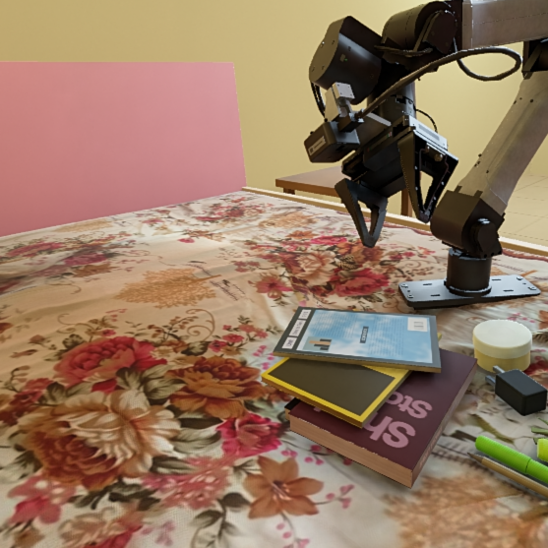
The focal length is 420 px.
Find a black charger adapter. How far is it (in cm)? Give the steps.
Position in the image: (528, 400)
Opposite edges: (507, 404), (528, 375)
Span in pixels = sqrt((528 - 507)**2 + (404 - 375)**2) = 36 px
Real span ~ 3.6 cm
Distance from the camera = focal length * real span / span in pixels = 420 * 3.6 / 36 = 42.0 cm
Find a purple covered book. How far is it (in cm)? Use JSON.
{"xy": [410, 406], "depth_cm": 38.5}
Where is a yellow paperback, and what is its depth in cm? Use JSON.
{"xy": [366, 386], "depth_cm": 40.5}
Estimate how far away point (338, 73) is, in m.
0.44
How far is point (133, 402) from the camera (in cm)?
44.0
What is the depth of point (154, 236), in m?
0.96
